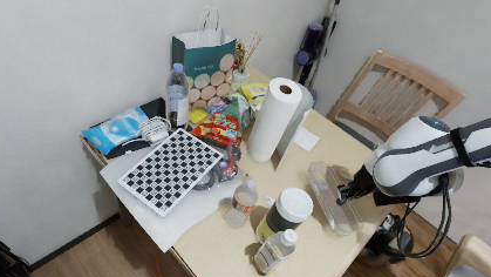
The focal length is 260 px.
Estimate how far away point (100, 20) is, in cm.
73.9
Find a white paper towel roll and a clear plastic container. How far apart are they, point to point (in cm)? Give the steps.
White paper towel roll: at (282, 126), depth ≈ 83.1 cm
Clear plastic container: at (340, 220), depth ≈ 81.5 cm
Difference in the image plane ≈ 34.3 cm
Depth difference = 83.1 - 81.5 = 1.6 cm
Straight-line distance = √(difference in the image plane² + depth difference²) = √(34.3² + 1.6²) = 34.3 cm
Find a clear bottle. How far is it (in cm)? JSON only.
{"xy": [181, 96], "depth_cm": 85.9}
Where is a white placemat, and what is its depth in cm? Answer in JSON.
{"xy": [171, 229], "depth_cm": 77.0}
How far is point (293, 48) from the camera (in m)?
1.607
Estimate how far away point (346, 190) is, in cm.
75.8
